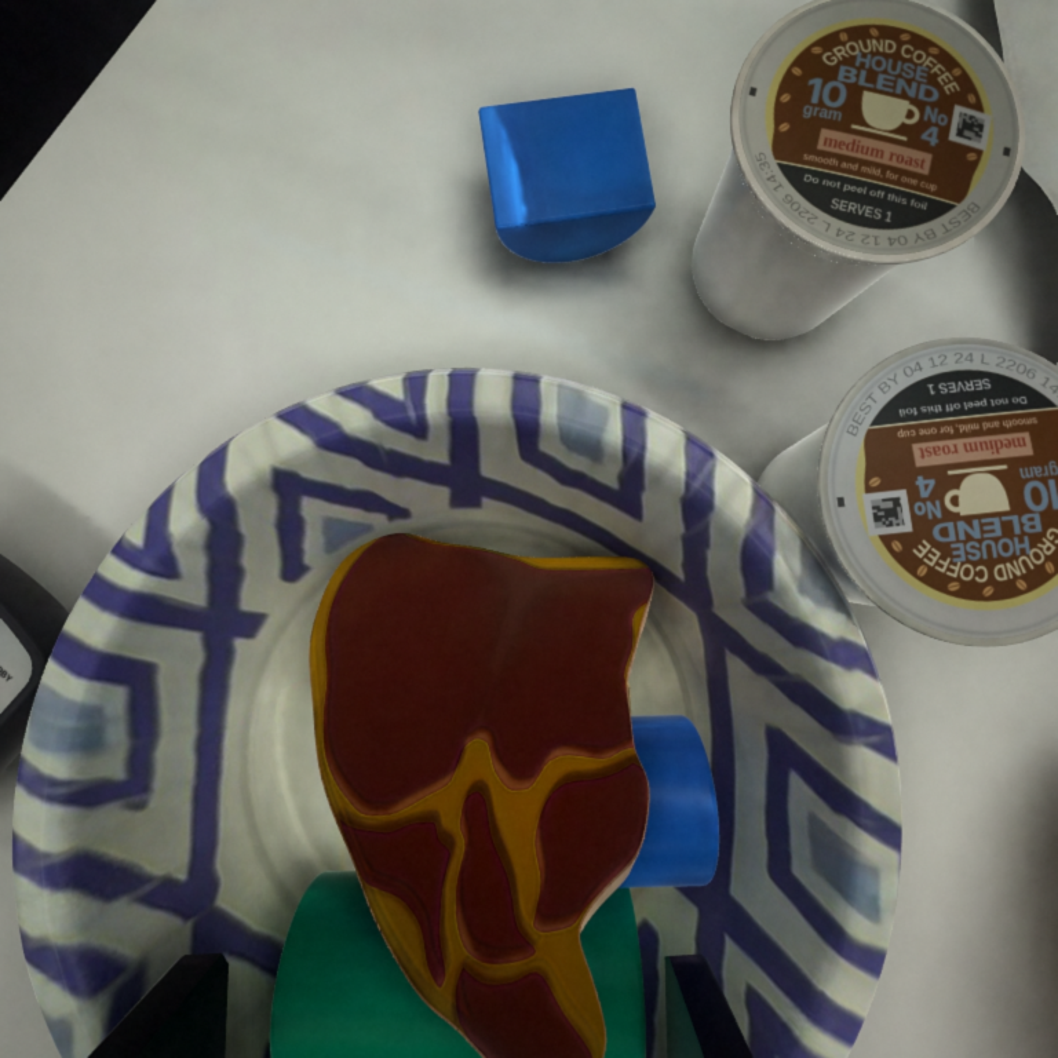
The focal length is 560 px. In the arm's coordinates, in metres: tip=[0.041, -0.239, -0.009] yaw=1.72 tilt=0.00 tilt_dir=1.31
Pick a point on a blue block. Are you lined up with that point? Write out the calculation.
Blue block: pixel (575, 178)
Where the gripper would land: (465, 898)
Offset right in the image ≈ 0.023 m
Offset up in the image ≈ 0.155 m
Image right, in the arm's axes = (cos(yaw), sin(yaw)) = (cos(1.72), sin(1.72)) = (-0.149, 0.989)
Image up, in the arm's axes = (-sin(yaw), cos(yaw)) = (-0.989, -0.149)
Move = offset right × image right + offset up × image up = 0.023 × (-0.149, 0.989) + 0.155 × (-0.989, -0.149) = (-0.157, 0.000) m
New position = tip + move = (0.041, -0.239) + (-0.157, 0.000) = (-0.116, -0.239) m
Distance to move = √((-0.157)² + 0.000²) = 0.157 m
Lined up (within 0.02 m)? 0.157 ≥ 0.02, so no
